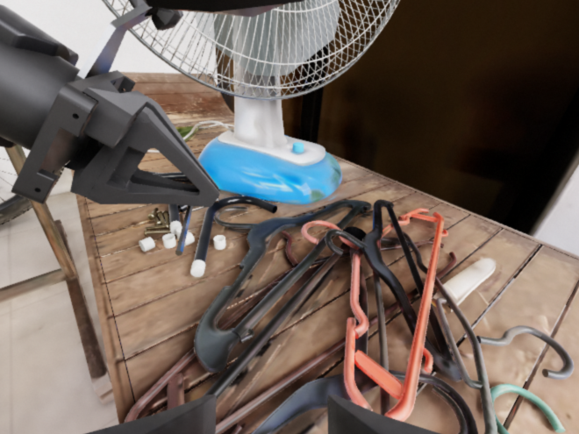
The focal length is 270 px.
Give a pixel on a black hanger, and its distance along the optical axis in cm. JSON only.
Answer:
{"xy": [376, 264], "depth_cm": 28.9}

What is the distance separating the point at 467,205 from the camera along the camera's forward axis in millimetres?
667

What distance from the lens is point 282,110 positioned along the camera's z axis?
1.043m

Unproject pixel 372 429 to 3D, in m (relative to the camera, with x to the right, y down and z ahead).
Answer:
(0.016, 0.042, 0.055)

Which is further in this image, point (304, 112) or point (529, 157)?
point (304, 112)

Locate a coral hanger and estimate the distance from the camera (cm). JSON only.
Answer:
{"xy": [400, 415], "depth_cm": 16.7}

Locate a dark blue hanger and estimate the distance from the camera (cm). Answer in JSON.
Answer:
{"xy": [315, 392], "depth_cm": 19.2}

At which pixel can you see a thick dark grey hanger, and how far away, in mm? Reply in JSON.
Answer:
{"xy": [214, 351], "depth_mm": 203}

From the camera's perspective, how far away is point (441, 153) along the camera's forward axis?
672mm

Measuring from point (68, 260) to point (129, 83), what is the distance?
0.620 metres

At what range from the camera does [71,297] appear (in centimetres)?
59.8

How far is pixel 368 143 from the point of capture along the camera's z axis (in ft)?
2.669

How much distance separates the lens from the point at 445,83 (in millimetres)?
620

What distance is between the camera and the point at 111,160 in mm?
158

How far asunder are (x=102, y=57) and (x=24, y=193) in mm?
83

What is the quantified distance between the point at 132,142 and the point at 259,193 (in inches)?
11.35

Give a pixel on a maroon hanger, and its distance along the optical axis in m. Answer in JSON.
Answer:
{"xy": [310, 365], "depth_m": 0.214}

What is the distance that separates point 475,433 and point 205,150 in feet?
1.621

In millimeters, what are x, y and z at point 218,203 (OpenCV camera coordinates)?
(-108, -21, 408)

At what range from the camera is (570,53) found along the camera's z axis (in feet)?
1.547
